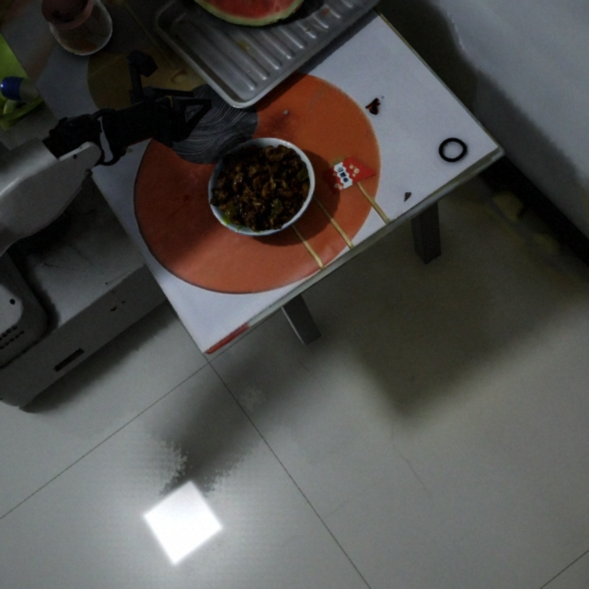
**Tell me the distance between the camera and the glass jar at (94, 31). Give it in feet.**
5.4 feet

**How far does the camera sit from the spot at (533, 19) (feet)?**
4.9 feet

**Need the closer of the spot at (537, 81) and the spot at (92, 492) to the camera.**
The spot at (537, 81)

